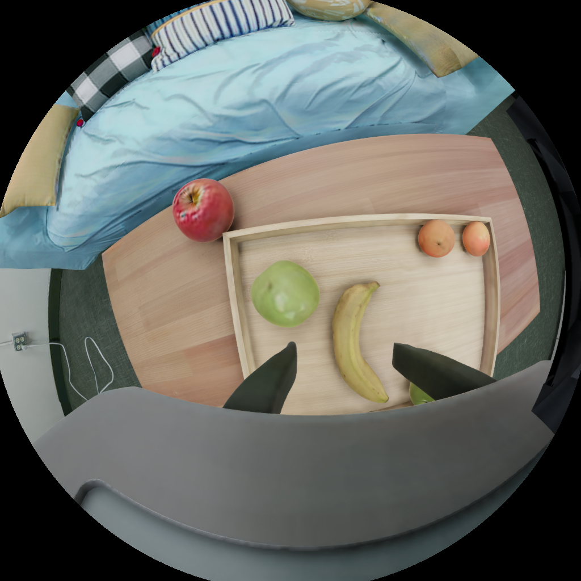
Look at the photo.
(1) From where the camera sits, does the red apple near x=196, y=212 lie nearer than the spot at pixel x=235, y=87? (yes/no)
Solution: yes
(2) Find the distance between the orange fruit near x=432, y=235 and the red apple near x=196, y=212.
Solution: I get 28 centimeters.
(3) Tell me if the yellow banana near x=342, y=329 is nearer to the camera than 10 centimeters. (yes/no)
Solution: no
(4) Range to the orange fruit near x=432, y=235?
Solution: About 21 centimeters from the camera.
